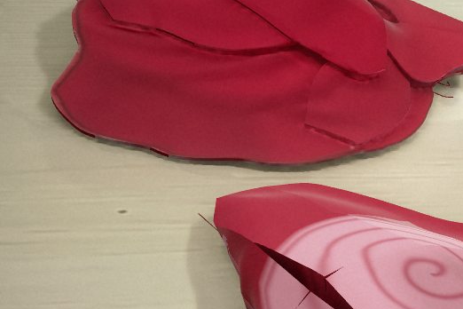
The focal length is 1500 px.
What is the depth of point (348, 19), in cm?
68.8
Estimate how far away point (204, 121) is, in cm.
65.9
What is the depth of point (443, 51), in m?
0.72
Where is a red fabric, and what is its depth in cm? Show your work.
Pixel: (180, 34)
Endpoints: (77, 50), (450, 76)
Size in pixels = √((450 − 77)² + (76 − 50)²) = 374 px
Physical size ≈ 17.6 cm
Distance from the camera = focal length × physical size ÷ size in pixels = 1500 × 17.6 ÷ 374 = 70.6 cm
